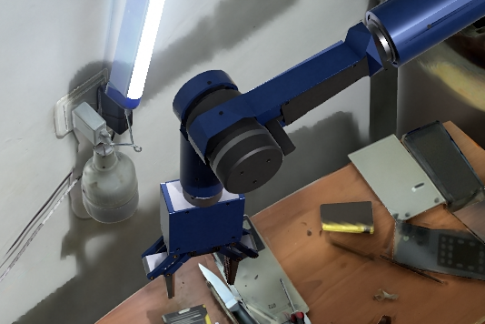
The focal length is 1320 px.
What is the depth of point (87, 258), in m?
1.92
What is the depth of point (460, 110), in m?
1.94
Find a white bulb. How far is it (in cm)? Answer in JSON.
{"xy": [114, 175], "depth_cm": 165.4}
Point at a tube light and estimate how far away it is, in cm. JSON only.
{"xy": [133, 53], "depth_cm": 152.9}
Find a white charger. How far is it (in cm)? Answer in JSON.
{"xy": [92, 123], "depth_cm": 160.4}
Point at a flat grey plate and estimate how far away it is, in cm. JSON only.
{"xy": [397, 171], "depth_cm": 170.1}
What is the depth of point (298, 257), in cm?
163.6
